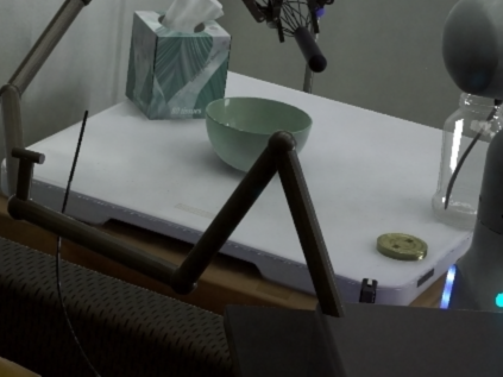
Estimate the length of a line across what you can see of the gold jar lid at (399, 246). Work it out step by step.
Real span ≈ 6.4 cm
Edges: (377, 242), (426, 252)
Apparent span = √((426 - 377)² + (252 - 242)²) = 50 px
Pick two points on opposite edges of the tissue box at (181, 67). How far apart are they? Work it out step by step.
Real span ≈ 15.4 cm
Edges: (128, 62), (226, 72)
Apparent span = √((226 - 128)² + (72 - 62)²) = 99 px
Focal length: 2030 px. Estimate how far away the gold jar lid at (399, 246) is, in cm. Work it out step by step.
Distance = focal length · real span / apparent span = 2030 · 6.4 / 50 = 259.8 cm
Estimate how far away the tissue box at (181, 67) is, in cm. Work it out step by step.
Distance = focal length · real span / apparent span = 2030 · 15.4 / 99 = 315.8 cm
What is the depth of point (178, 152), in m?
2.86
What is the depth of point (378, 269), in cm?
254.4
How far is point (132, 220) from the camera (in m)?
2.65
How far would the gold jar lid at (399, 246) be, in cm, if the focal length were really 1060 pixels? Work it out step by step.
Distance = focal length · real span / apparent span = 1060 · 6.4 / 50 = 135.7 cm
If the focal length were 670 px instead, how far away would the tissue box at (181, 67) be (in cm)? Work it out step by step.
Distance = focal length · real span / apparent span = 670 · 15.4 / 99 = 104.2 cm
